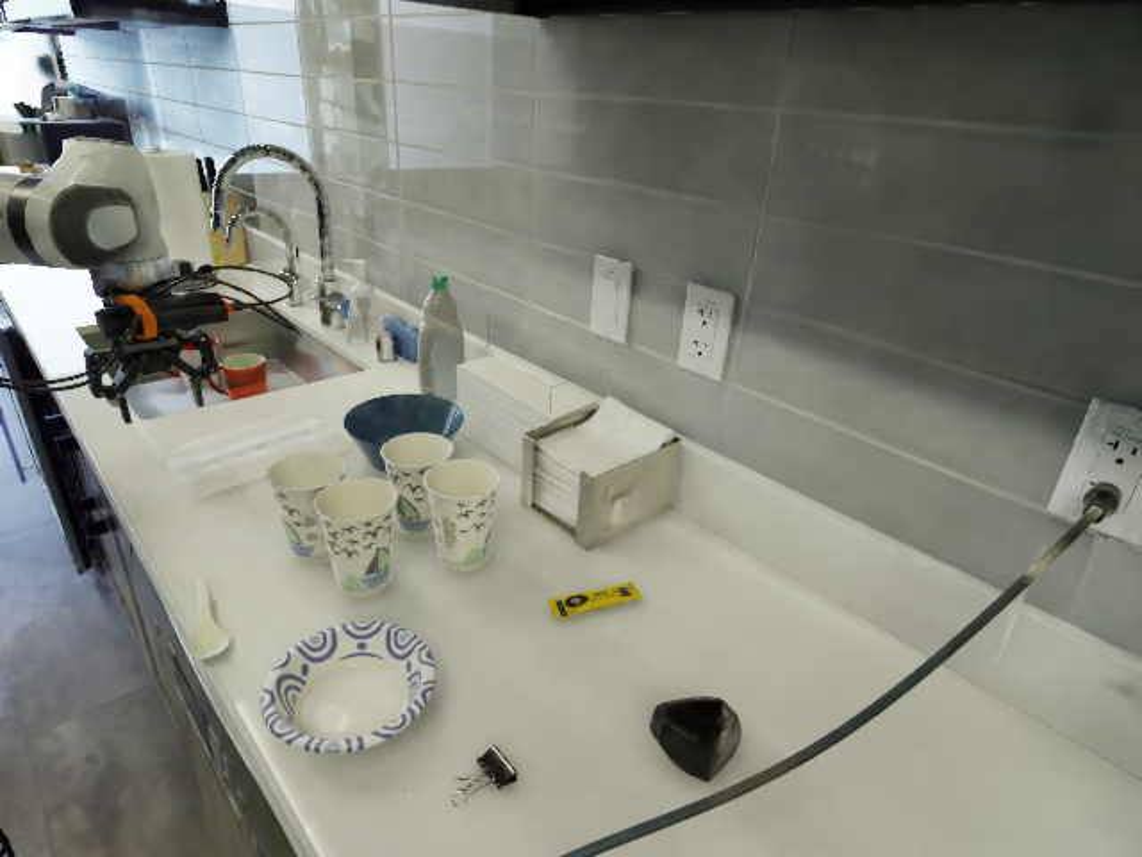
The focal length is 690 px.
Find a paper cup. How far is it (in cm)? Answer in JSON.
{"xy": [323, 468], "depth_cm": 83.8}
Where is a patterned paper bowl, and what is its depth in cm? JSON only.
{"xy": [341, 690], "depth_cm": 65.5}
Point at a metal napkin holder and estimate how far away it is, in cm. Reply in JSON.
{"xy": [604, 502], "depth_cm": 85.5}
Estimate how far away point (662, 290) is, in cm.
90.3
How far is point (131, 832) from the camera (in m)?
1.377
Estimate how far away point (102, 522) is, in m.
1.360
